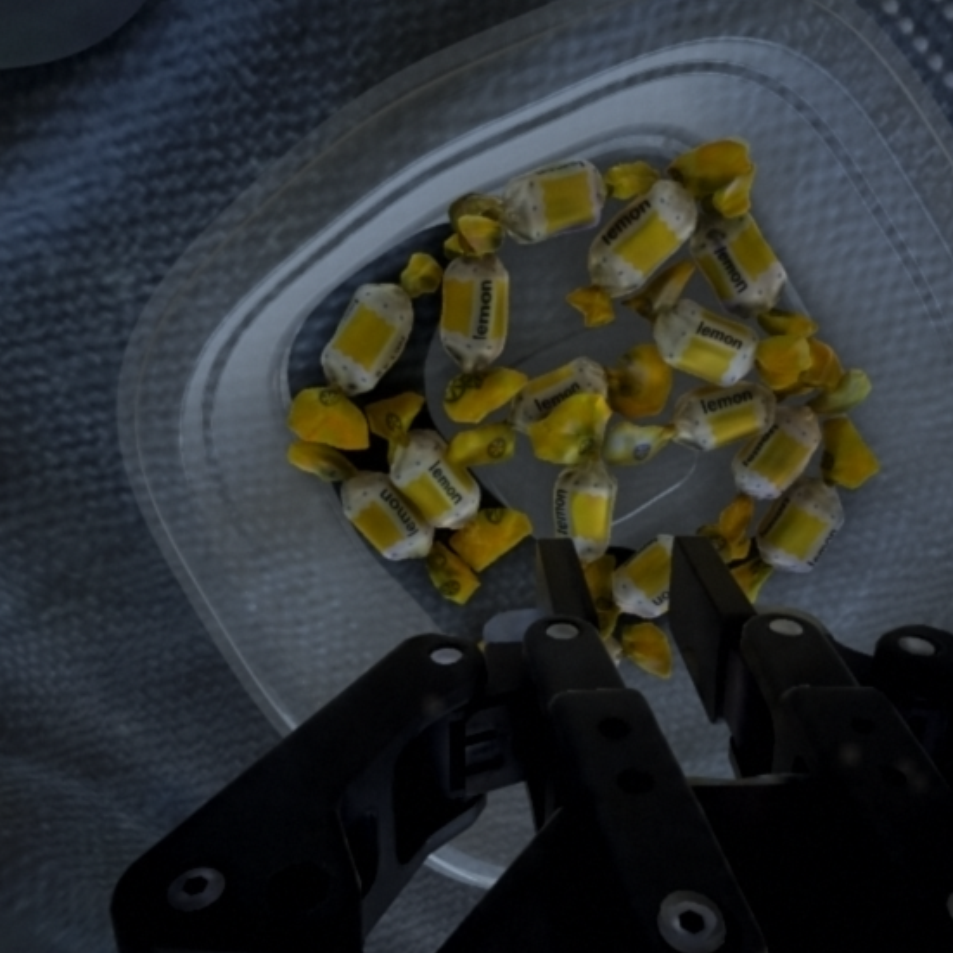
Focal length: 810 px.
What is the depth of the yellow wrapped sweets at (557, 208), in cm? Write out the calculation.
Real span ≈ 1.5 cm
Endpoints: (546, 165), (564, 233)
Span in the image = √((564 - 546)² + (233 - 165)²) = 70 px
Depth = focal length × real span / span in the image = 810 × 1.5 / 70 = 17.4 cm
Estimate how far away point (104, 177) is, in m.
0.185
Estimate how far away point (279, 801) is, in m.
0.088
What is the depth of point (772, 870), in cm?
8.2
